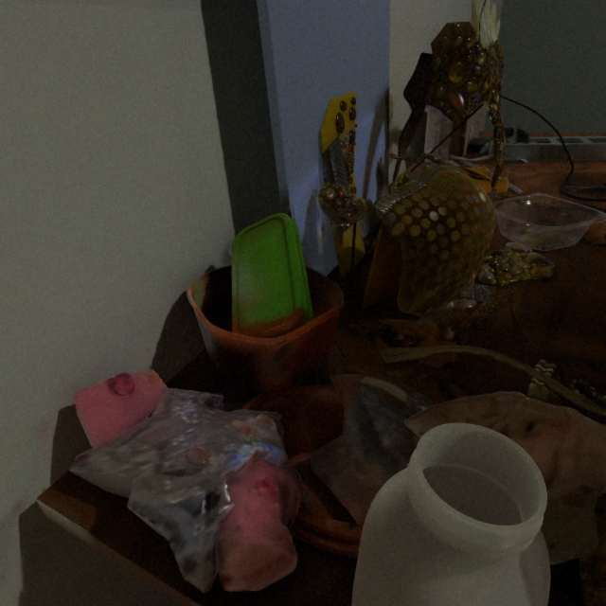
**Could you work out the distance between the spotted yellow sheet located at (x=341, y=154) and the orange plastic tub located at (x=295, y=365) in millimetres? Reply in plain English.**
Going straight from the spotted yellow sheet located at (x=341, y=154) to the orange plastic tub located at (x=295, y=365) covers 286 mm.

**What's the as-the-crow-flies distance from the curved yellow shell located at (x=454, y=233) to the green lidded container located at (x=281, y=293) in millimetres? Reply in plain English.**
The estimated distance from the green lidded container located at (x=281, y=293) to the curved yellow shell located at (x=454, y=233) is 198 mm.

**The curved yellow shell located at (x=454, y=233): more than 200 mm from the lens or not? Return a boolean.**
true

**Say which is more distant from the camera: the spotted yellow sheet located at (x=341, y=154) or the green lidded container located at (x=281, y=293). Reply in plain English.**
Depth comparison of the spotted yellow sheet located at (x=341, y=154) and the green lidded container located at (x=281, y=293): the farther is the spotted yellow sheet.

